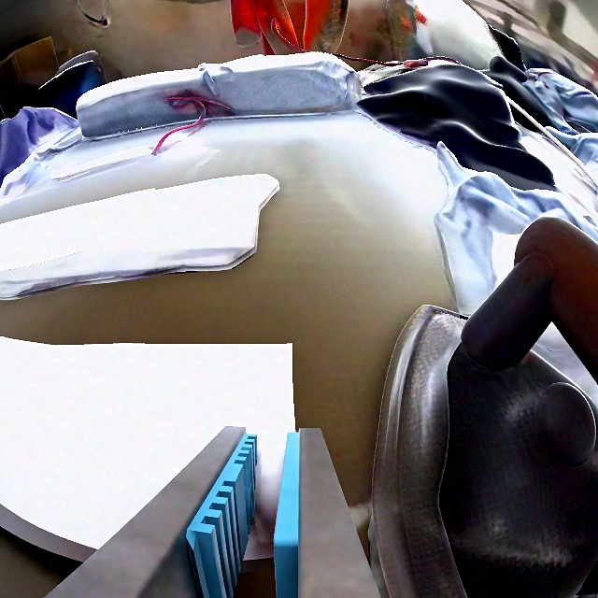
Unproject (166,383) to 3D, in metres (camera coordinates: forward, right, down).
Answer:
(0.101, -0.050, 0.032)

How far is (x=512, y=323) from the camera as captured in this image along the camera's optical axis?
8.6 centimetres

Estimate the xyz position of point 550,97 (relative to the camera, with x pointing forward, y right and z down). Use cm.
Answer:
(44.1, 66.1, -52.9)

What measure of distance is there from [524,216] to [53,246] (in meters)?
0.40

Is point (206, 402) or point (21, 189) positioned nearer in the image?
point (206, 402)

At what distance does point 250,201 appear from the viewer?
8.33 inches

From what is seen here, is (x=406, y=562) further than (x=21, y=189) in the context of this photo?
No

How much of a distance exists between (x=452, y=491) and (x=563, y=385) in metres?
0.07

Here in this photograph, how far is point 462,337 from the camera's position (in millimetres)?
112

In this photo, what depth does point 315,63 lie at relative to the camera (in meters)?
0.30

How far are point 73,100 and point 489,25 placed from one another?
1041mm

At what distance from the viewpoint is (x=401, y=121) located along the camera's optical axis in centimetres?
32.1

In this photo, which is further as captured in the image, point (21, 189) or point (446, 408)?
point (21, 189)

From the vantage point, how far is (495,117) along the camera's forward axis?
328 mm

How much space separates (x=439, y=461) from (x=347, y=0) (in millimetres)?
687

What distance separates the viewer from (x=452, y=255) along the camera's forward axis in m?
0.19

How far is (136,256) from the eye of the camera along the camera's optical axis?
17.8 centimetres
